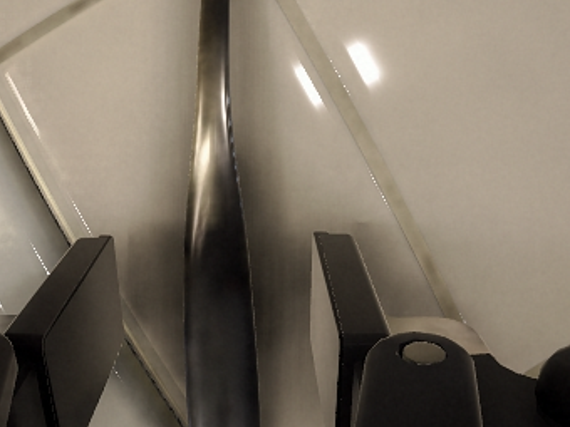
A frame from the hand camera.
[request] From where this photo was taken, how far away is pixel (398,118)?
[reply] 113 mm.
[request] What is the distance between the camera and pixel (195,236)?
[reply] 104 mm.
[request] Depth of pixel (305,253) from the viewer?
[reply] 116 mm.
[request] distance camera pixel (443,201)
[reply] 115 mm.
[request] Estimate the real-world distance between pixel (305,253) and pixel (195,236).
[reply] 23 mm.
